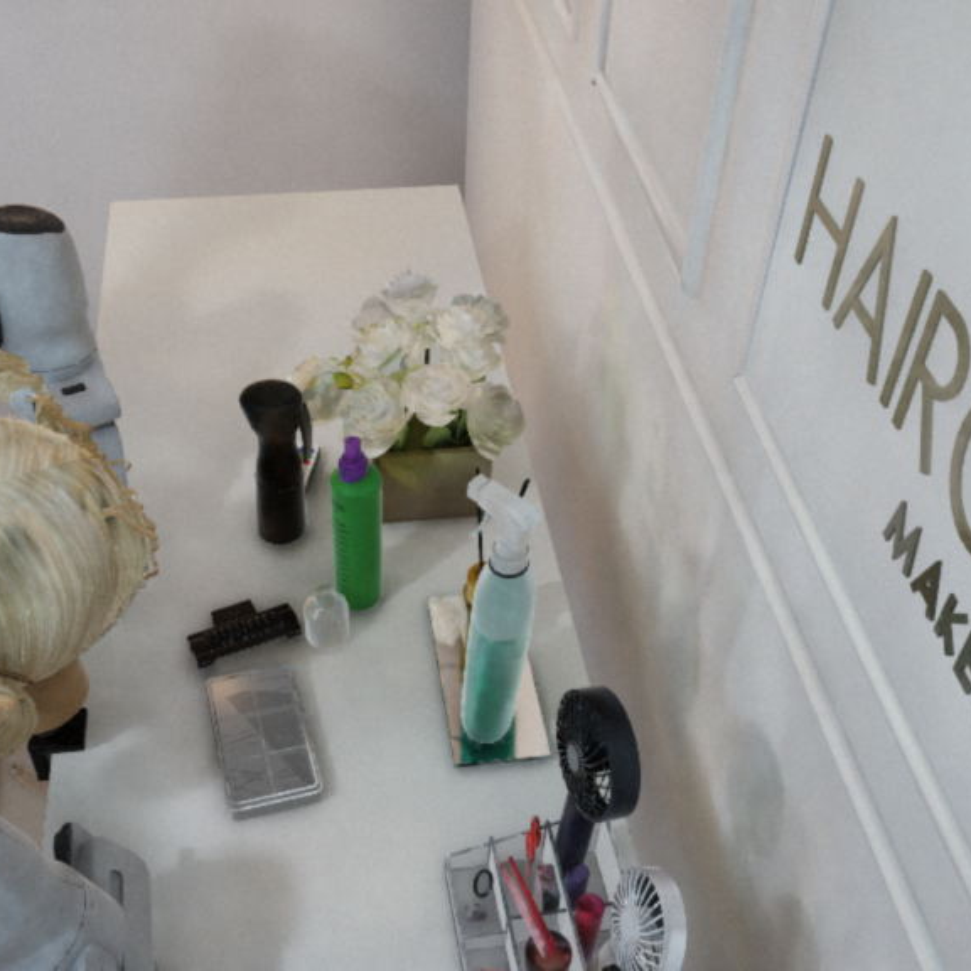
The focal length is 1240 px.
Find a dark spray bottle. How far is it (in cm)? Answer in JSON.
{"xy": [284, 477], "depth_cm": 116.9}
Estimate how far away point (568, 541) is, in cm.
179.6
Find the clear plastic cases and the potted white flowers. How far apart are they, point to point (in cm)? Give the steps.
Clear plastic cases: at (243, 729), depth ≈ 104.8 cm
Potted white flowers: at (452, 432), depth ≈ 124.4 cm
Gap across the image ≈ 31.5 cm
Depth gap = 124.4 − 104.8 = 19.6 cm
Total distance = √(gap across the image² + depth gap²) = √(31.5² + 19.6²) = 37.1 cm
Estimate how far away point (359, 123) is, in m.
2.466
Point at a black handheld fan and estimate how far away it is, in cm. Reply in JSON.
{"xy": [582, 730], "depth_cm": 85.9}
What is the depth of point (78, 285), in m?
1.091
